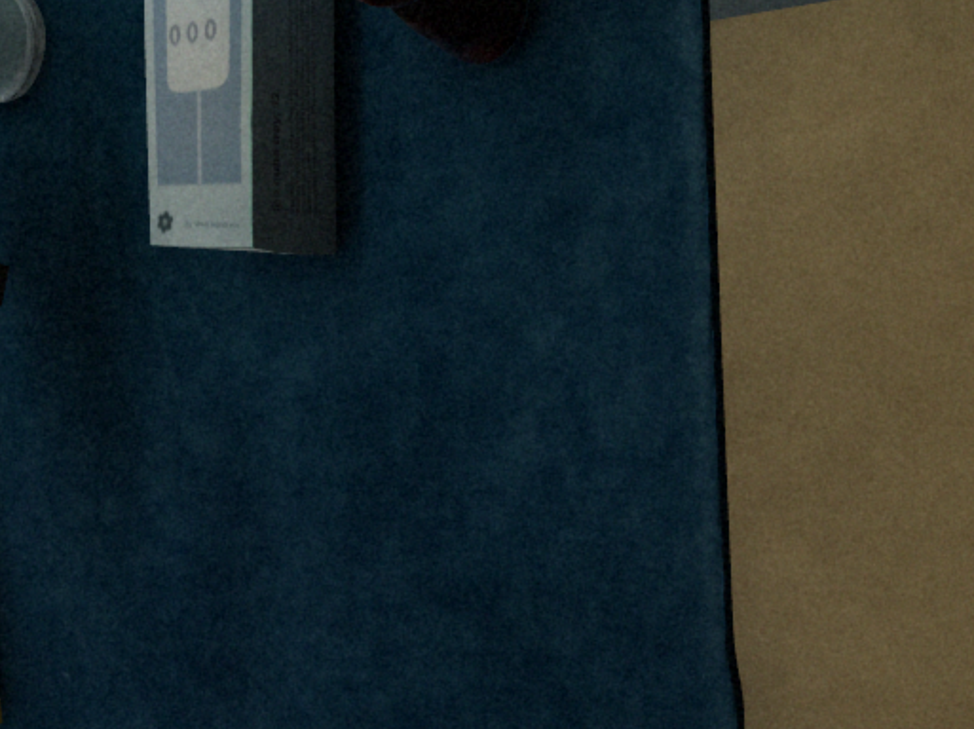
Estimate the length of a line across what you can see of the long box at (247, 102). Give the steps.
Real size ≈ 9.6 cm
Edge pixels: (146, 104), (333, 102)
Size in the image = √((333 − 146)² + (104 − 102)²) = 187 px
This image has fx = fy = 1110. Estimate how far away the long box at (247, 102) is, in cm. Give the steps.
Distance from the camera = focal length × real size / size in the image = 1110 × 9.6 / 187 = 57.0 cm
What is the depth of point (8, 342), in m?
0.740
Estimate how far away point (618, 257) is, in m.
0.551
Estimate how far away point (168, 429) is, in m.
0.685
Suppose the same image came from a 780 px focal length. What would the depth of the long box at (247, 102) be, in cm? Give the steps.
Distance from the camera = focal length × real size / size in the image = 780 × 9.6 / 187 = 40.0 cm
